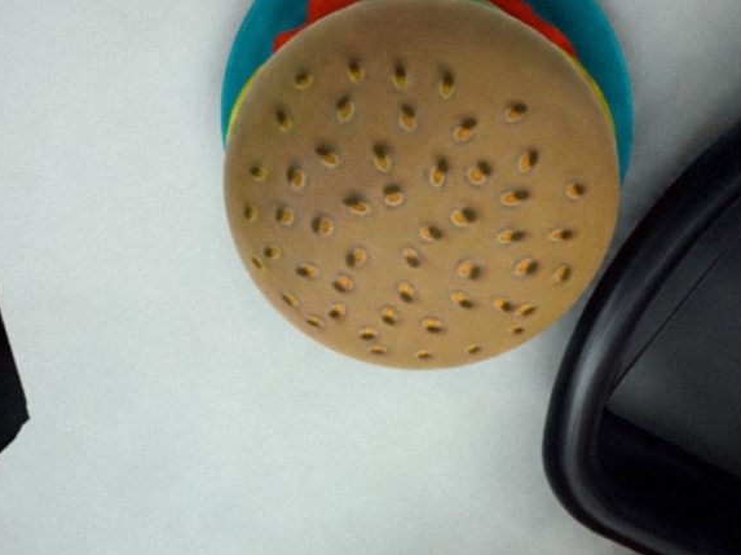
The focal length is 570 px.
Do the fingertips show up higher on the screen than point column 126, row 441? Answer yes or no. yes
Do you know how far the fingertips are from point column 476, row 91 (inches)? 1.2 inches
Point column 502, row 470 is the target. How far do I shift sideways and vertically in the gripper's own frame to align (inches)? right: 1.0 inches, down: 4.0 inches
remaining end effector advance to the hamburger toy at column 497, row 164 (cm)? 0.7 centimetres
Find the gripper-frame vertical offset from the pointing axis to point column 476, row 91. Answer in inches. up: 1.0 inches
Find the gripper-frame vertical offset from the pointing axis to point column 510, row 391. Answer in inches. down: 2.8 inches
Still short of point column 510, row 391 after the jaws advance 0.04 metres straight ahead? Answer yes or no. yes
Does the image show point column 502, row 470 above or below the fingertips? below
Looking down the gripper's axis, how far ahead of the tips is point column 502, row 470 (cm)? 7.7 centimetres
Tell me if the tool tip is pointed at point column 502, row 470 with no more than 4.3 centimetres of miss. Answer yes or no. no
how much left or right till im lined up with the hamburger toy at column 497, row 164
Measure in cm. right: 1.4 centimetres
